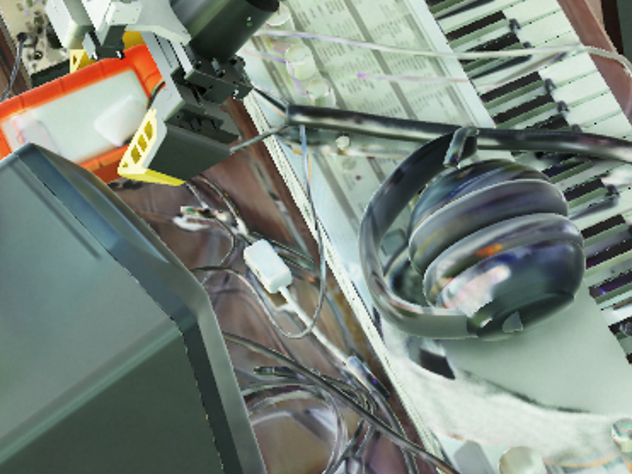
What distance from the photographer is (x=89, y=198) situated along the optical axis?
2.560 metres

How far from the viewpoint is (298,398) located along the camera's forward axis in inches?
109.73

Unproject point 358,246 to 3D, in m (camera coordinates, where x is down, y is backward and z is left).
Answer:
(0.006, -2.730, -0.027)

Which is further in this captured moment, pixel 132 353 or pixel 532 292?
pixel 532 292

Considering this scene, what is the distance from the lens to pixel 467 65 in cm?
285.9

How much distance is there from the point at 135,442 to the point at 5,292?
0.118 meters

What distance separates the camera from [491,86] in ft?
9.362

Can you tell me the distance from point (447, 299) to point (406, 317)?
2.9 centimetres

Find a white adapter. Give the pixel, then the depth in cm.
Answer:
(266, 265), 283.2 cm

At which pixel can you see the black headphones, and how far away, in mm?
(513,236), 2680 mm

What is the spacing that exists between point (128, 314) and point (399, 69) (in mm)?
424

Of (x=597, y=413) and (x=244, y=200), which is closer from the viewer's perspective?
(x=597, y=413)

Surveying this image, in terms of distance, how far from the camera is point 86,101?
276.2 centimetres

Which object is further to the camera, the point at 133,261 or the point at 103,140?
the point at 103,140

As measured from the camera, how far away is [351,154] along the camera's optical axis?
2823 millimetres

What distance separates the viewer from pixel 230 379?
8.513 ft

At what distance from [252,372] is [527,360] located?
19.6cm

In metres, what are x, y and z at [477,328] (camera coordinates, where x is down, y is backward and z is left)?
(0.057, -2.690, -0.102)

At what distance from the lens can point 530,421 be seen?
8.825 ft
